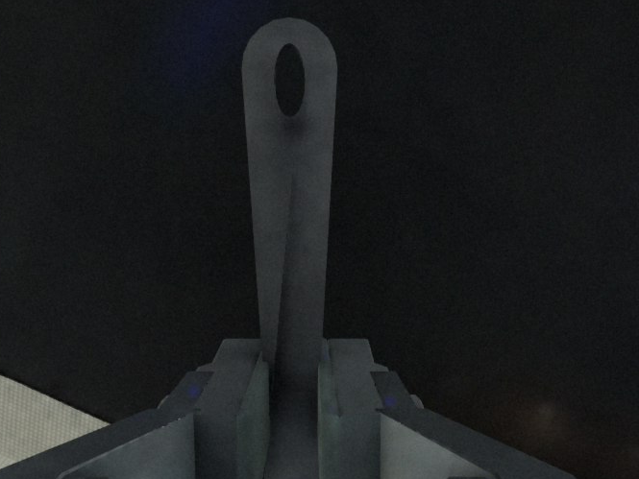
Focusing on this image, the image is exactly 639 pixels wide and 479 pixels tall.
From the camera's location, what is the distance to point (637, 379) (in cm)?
21.6

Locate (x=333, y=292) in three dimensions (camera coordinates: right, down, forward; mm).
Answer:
(7, 29, 209)

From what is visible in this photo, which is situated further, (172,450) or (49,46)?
(49,46)

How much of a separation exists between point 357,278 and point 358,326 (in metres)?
0.026

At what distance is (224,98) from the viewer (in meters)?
0.201

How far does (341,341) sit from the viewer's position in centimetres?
8.8

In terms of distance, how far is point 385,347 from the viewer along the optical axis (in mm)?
211

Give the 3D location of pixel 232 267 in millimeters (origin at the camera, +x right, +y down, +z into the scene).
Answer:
(-47, 15, 206)

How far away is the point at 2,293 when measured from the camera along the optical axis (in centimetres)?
20.4

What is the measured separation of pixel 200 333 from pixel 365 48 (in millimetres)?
172

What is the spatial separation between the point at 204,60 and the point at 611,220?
0.744 ft

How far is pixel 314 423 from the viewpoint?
7.7cm

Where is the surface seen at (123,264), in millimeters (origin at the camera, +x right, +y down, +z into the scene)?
(-105, 14, 205)

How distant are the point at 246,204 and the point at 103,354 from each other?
0.113 m

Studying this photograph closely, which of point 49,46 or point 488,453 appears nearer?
point 488,453

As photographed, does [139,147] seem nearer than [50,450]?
No

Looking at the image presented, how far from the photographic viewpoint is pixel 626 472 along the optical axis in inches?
8.62

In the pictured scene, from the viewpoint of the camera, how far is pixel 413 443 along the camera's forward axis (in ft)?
0.161

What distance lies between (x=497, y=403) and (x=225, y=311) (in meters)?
0.157

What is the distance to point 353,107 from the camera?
0.667 ft

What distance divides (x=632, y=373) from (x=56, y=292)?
12.42 inches
